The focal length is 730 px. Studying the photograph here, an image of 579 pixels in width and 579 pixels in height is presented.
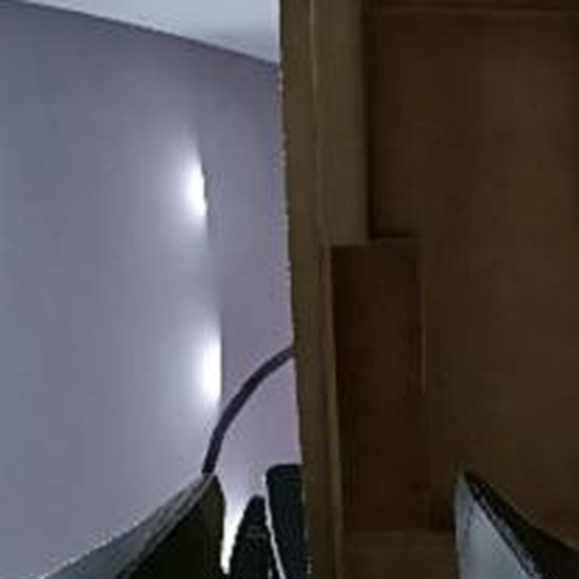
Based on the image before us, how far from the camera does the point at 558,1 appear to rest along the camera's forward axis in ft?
0.466

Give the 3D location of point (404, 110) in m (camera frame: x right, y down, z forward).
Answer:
(0.024, -0.040, 0.157)

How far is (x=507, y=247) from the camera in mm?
158

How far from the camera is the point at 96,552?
97 millimetres

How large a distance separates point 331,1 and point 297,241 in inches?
1.79

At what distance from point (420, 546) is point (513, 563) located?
0.072 metres

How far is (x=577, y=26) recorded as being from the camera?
5.97 inches

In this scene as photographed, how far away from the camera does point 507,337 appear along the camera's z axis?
16.0 cm

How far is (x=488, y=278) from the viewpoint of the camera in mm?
159

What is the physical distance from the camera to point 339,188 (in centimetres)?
13.3

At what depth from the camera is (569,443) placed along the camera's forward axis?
0.162 metres

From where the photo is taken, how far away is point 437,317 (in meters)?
0.161

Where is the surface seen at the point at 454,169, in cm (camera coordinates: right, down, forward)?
(3.5, -2.7, 15.8)

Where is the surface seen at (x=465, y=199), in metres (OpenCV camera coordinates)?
(0.038, -0.020, 0.158)
